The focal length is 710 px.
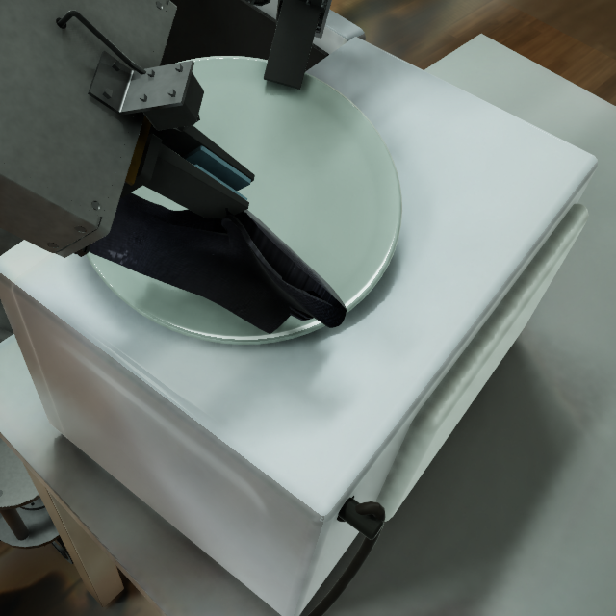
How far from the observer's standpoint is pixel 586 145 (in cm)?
108.0

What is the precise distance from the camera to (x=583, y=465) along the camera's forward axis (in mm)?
748

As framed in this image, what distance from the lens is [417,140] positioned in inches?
25.05

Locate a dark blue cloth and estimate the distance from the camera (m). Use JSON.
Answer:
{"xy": [154, 249], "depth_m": 0.425}

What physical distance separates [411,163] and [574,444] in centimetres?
36.6

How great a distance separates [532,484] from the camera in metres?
0.729

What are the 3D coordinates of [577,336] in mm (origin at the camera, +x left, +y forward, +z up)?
(-323, 853, -34)

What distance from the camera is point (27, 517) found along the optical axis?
3.736 feet

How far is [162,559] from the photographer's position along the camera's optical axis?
2.120 ft

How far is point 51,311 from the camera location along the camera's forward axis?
0.488 metres

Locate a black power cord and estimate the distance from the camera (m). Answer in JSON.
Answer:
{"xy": [338, 586], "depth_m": 0.484}

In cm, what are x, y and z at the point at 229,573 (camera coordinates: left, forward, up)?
(7.1, 64.5, -24.1)

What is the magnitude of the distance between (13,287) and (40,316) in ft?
0.092

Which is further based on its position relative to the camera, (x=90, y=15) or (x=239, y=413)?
(x=239, y=413)

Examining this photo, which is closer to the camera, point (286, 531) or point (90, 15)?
point (90, 15)

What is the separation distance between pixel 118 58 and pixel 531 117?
891mm

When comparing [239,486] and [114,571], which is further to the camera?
[114,571]

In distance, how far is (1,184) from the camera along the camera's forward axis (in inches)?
11.91

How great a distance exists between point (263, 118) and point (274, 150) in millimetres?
30
